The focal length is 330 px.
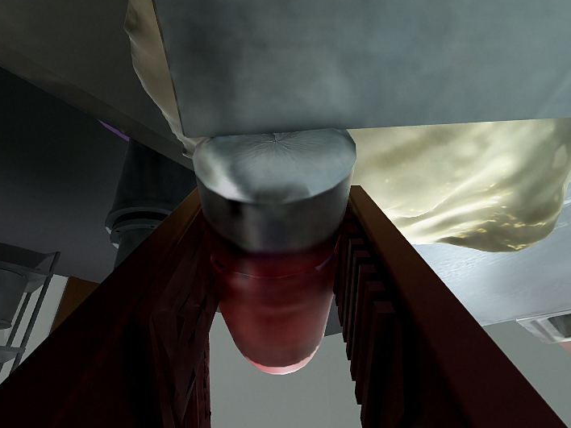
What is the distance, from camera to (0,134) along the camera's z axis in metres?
1.320

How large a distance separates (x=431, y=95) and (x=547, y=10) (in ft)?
0.047

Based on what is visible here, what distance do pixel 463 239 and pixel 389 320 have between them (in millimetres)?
280

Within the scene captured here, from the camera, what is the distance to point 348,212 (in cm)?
6.4

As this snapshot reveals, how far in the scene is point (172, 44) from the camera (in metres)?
0.035

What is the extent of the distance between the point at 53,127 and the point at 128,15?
146.3 centimetres

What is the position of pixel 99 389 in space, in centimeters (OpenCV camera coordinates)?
(-1.7, 1.6, 3.0)

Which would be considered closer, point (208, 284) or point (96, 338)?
point (96, 338)

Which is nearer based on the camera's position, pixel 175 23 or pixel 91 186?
pixel 175 23

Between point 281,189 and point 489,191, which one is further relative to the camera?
point 489,191

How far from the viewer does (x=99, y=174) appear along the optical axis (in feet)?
5.085

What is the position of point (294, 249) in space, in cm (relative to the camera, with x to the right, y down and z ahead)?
(0.1, 0.6, 5.2)

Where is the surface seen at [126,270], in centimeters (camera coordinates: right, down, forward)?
(-2.1, 0.7, 4.3)

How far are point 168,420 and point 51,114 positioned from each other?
1545 millimetres

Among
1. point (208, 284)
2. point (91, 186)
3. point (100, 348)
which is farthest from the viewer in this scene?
point (91, 186)

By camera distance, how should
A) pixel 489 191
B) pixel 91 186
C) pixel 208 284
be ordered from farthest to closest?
pixel 91 186
pixel 489 191
pixel 208 284

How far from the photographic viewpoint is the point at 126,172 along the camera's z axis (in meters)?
0.580

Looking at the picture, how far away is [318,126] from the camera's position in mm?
47

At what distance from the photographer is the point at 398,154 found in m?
0.175

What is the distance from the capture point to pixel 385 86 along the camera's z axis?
4.3 centimetres

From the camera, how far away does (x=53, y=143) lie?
4.511ft

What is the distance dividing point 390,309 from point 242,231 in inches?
0.90

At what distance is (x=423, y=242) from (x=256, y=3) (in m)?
0.280
